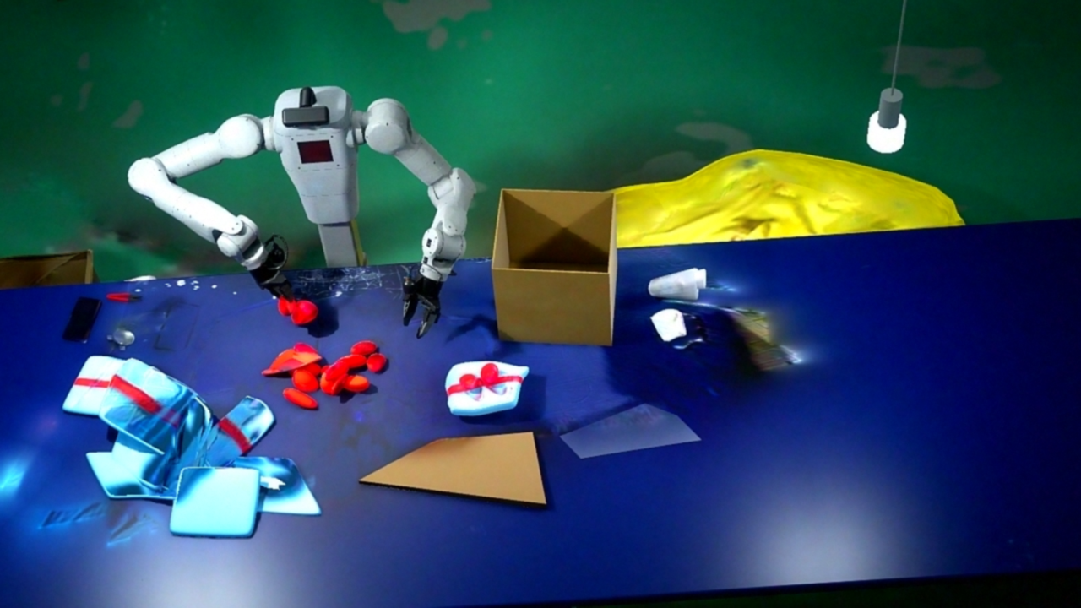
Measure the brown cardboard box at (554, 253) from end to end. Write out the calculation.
True size ≈ 42.6 cm
Opposite edges: (551, 343), (557, 190)
Size in pixels = √((557 − 551)² + (343 − 190)²) = 153 px
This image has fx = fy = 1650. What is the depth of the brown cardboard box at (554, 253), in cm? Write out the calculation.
Distance = focal length × true size / size in pixels = 1650 × 42.6 / 153 = 459.4 cm
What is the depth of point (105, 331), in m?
4.733
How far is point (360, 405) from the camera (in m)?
4.506
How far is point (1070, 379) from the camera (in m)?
4.433
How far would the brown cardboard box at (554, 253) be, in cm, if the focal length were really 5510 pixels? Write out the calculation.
Distance = focal length × true size / size in pixels = 5510 × 42.6 / 153 = 1534.2 cm
